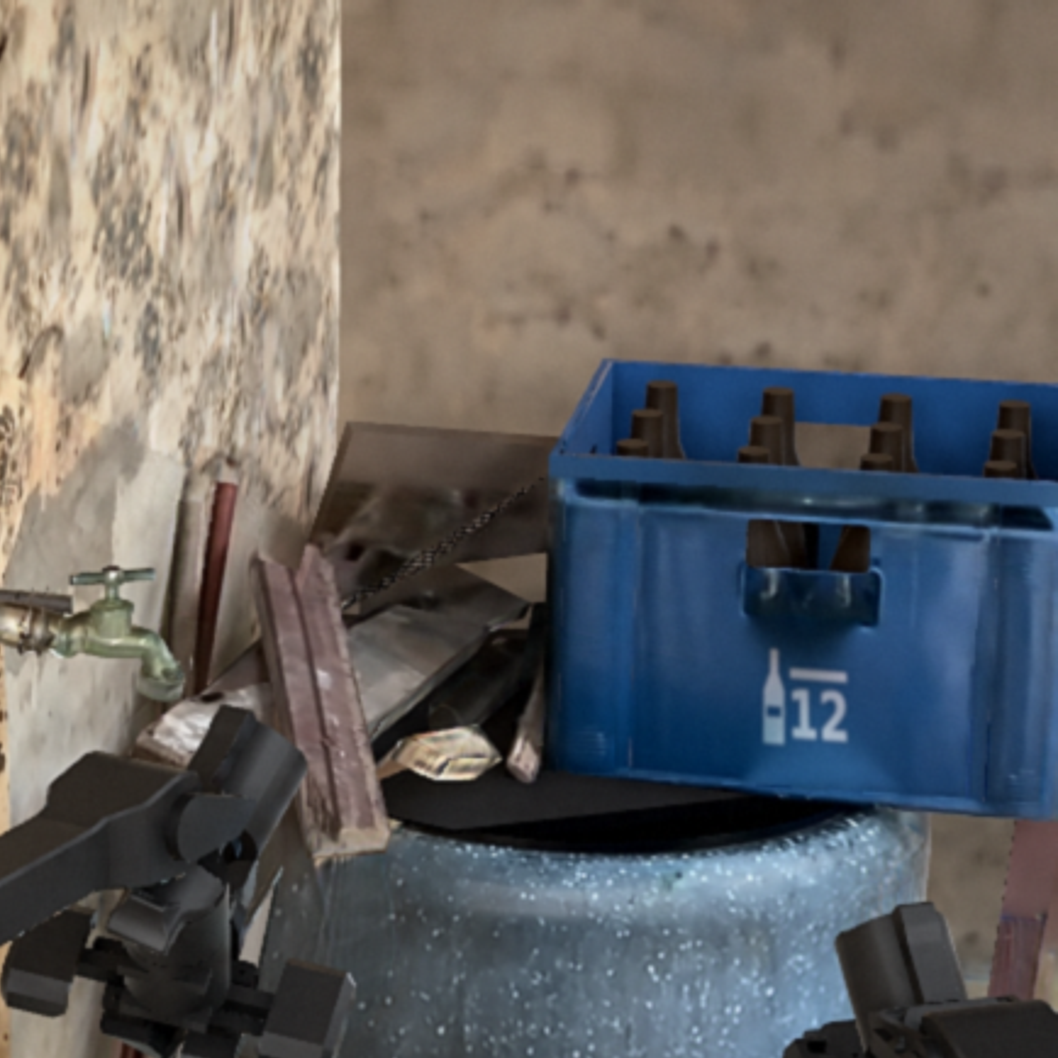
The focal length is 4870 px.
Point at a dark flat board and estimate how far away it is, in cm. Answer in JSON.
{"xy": [374, 520], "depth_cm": 370.6}
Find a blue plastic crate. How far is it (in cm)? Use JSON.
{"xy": [698, 486], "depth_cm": 356.0}
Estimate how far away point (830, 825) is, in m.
3.574
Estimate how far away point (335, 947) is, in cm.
354.7
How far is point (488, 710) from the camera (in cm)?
375.5
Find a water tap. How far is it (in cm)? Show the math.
Pixel: (162, 681)
Edge pixels: (73, 614), (179, 662)
Size in the image = sqrt((179 - 73)^2 + (662 - 614)^2) = 116 px
Actual size ≈ 6.6 cm
Depth = focal length * actual size / size in the image = 4870 * 6.6 / 116 = 277.1 cm
